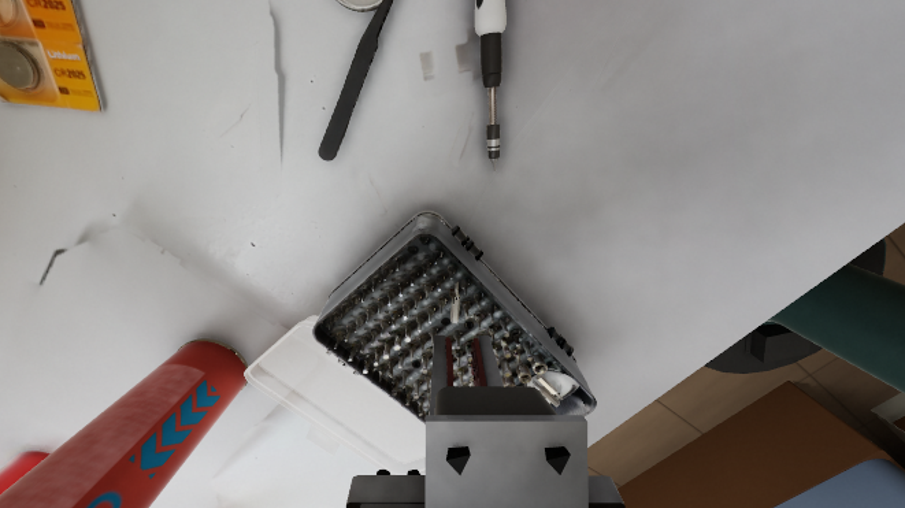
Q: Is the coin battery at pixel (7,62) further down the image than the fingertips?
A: No.
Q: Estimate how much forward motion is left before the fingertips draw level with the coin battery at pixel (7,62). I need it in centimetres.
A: Around 6.8 cm.
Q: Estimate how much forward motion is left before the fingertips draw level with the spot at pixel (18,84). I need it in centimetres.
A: Around 6.8 cm.
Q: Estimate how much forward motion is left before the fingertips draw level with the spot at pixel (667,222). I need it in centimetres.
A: Around 7.2 cm.
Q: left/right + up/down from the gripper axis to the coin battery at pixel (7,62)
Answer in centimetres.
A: Left: 23.3 cm, up: 12.8 cm.
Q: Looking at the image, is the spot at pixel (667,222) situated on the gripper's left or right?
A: Right.
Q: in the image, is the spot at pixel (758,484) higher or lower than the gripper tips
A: Lower.
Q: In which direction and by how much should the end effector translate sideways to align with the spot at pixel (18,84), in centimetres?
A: Left: 23.2 cm.
